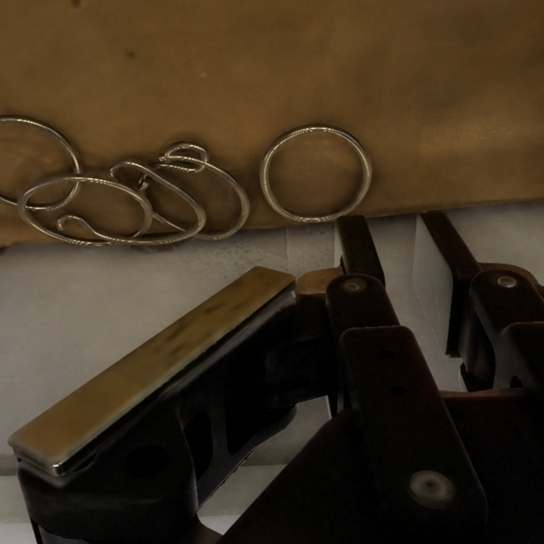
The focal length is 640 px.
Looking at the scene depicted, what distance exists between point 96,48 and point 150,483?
0.120 m

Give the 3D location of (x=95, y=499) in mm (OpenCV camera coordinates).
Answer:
(-22, 28, 79)

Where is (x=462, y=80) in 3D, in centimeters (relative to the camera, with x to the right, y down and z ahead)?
(5.2, -5.2, 17.4)

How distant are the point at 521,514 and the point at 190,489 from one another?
0.041 meters

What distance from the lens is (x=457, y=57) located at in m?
0.168

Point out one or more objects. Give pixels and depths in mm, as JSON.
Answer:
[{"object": "metal ring", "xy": [330, 129], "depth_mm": 180}]

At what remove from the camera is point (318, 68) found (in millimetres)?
168

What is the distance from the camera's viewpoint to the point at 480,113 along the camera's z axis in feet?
0.604

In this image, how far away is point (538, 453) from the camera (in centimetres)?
8.6

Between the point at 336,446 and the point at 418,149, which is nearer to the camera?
the point at 336,446

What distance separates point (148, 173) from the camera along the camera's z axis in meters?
0.188

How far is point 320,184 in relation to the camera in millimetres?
198

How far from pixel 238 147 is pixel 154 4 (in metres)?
0.049

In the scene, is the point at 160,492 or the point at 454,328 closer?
the point at 160,492

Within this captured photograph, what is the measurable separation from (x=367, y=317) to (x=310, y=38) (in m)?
0.083

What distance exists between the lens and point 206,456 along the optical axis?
11.0 cm

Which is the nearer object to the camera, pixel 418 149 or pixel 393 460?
pixel 393 460

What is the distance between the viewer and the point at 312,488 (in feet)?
0.269
